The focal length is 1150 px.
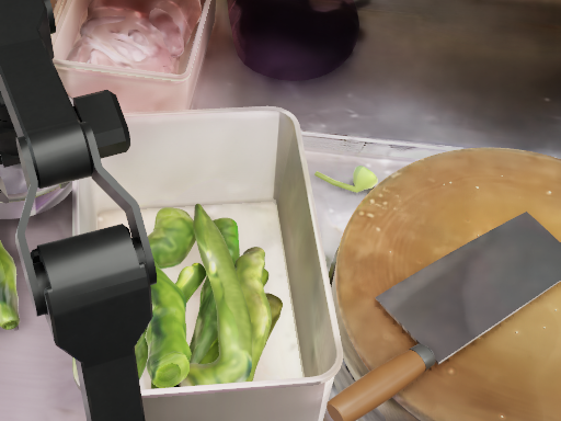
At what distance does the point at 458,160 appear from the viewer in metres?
1.242

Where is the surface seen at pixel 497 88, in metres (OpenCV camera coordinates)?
(0.277, -0.155, 1.456)

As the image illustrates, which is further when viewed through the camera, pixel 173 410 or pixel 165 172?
pixel 165 172

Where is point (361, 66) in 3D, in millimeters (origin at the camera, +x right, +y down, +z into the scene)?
(103, -185, 1472)

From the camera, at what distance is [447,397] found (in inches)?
41.66

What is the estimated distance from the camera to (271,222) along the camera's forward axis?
4.322 feet

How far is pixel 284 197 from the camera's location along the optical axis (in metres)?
1.292

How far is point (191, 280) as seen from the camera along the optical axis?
122.2 cm

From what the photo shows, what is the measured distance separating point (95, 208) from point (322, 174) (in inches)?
10.67

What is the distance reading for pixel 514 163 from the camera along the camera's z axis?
4.090 ft

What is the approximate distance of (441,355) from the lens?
3.527 ft

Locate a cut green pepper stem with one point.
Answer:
(365, 181)

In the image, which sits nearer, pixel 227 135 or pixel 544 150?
pixel 227 135

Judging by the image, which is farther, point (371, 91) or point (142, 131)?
point (371, 91)

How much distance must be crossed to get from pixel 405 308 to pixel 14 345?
0.409 metres

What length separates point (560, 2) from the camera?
5.189 ft

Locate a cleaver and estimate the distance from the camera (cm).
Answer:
[454,300], 111.8 cm

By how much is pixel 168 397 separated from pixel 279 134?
370mm

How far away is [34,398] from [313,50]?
56.9cm
